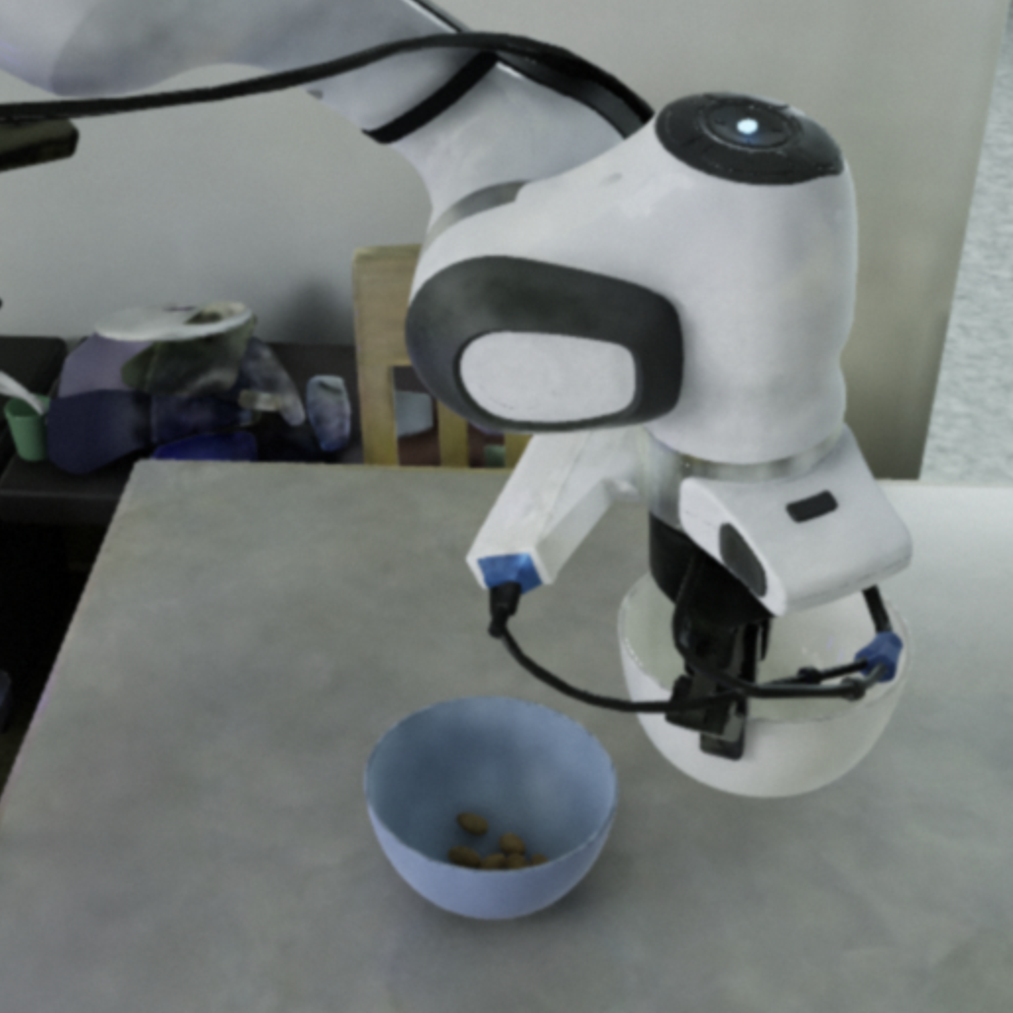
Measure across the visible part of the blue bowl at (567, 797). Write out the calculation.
True span ≈ 14.7 cm
Edges: (368, 807), (615, 807)
Span in the image = 615 − 368 = 247 px
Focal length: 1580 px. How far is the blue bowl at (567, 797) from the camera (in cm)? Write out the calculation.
Depth = focal length × true span / span in the image = 1580 × 14.7 / 247 = 94.0 cm
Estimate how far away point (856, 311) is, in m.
2.129
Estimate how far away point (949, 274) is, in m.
2.084
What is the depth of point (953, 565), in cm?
122.2
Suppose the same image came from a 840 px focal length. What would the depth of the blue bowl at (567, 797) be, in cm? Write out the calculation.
Depth = focal length × true span / span in the image = 840 × 14.7 / 247 = 50.0 cm
